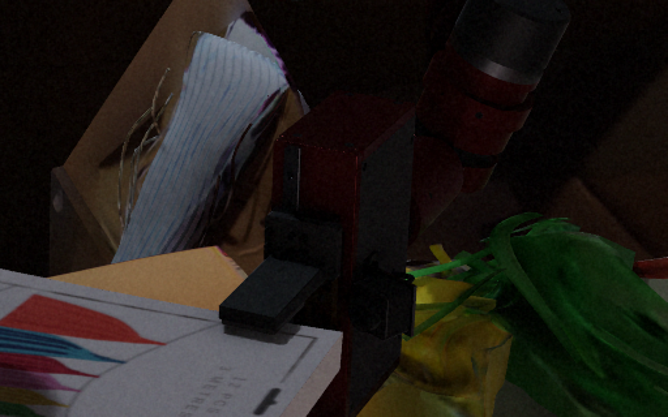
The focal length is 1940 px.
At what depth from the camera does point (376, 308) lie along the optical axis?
0.922 metres

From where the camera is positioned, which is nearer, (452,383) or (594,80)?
(452,383)

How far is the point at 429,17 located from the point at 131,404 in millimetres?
439

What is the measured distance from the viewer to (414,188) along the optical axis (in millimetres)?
1036

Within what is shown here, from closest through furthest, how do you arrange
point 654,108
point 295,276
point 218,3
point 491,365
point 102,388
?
point 102,388
point 295,276
point 491,365
point 218,3
point 654,108

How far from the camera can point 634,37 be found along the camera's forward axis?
7.279 ft

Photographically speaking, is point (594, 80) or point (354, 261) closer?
point (354, 261)

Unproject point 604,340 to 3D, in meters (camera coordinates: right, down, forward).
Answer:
(0.171, 0.084, 1.224)

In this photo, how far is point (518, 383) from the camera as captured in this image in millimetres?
1236

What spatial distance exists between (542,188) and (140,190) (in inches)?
16.57

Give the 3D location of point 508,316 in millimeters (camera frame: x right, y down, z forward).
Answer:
(109, 67, 1213)

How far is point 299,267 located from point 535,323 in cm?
33.1

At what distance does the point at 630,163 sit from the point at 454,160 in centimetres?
93.4

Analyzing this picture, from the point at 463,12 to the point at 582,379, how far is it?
0.261 meters

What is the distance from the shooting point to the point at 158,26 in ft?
6.104

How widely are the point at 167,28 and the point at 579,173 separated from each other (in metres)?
0.449

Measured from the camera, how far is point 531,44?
106.8cm

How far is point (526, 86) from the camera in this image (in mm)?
1087

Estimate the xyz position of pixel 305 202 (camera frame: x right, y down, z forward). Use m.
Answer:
(-0.014, -0.003, 0.935)

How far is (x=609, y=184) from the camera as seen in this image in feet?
6.419

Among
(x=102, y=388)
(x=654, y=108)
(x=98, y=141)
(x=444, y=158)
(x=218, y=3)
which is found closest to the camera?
(x=102, y=388)

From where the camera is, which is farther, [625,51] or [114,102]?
[625,51]

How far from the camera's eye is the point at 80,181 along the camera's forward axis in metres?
1.884
